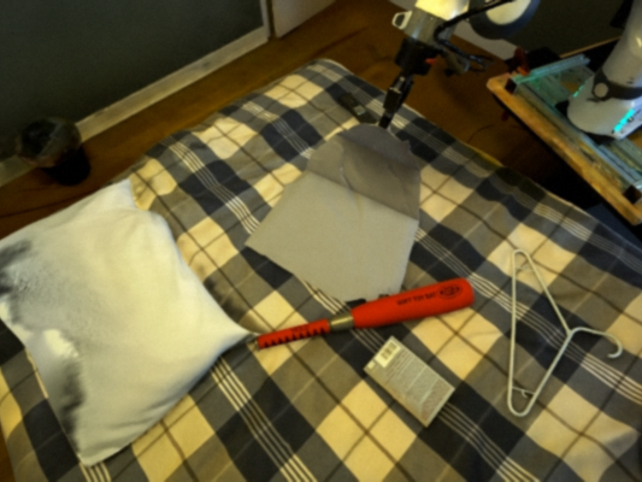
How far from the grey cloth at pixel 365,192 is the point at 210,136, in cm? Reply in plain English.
The point at 210,136 and the grey cloth at pixel 365,192 sit about 51.9 cm from each other.
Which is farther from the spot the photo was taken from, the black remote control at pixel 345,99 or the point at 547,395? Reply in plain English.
Between the black remote control at pixel 345,99 and the point at 547,395, the object deeper in the scene is the black remote control at pixel 345,99.
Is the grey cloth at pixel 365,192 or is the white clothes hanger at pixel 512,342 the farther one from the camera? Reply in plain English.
Given the grey cloth at pixel 365,192 and the white clothes hanger at pixel 512,342, the farther one from the lens is the grey cloth.
